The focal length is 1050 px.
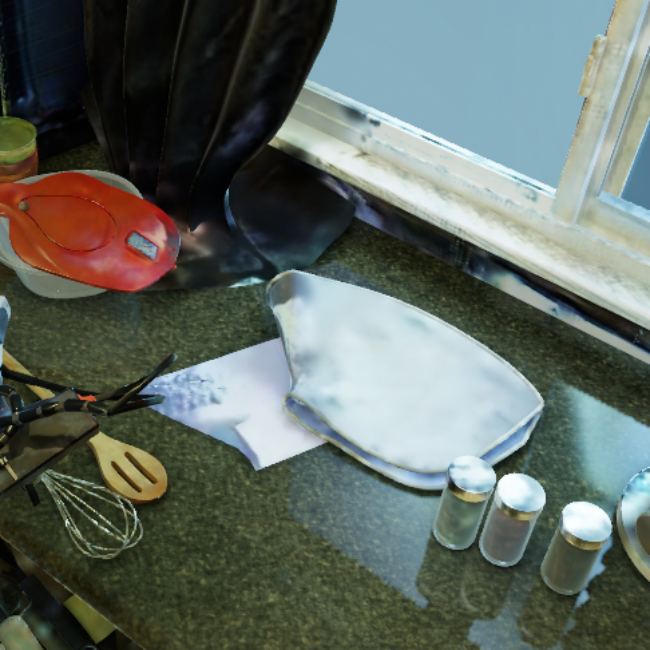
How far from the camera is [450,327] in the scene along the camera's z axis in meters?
1.215

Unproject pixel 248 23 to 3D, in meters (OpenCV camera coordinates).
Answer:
(-0.090, -0.356, 1.217)

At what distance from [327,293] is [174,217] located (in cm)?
24.4

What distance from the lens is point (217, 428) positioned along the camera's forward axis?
1104 millimetres

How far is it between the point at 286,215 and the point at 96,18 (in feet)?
1.155

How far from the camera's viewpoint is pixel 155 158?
133.5cm

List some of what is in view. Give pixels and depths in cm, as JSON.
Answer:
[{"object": "red rounded slab", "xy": [100, 220], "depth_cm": 118.2}, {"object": "flat white slab", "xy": [388, 379], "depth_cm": 116.4}]

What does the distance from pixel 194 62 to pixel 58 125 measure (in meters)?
0.262

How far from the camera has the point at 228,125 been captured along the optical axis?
4.128ft

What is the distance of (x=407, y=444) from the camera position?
110.3cm

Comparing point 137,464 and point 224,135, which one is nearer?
point 137,464

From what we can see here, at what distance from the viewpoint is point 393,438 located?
3.631ft

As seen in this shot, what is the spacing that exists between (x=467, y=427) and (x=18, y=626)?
0.508m

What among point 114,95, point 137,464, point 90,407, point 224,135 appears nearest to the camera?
point 90,407

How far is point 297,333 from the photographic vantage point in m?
1.159

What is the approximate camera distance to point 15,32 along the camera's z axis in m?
1.265

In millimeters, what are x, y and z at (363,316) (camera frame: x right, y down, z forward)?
(43, -10, 1207)
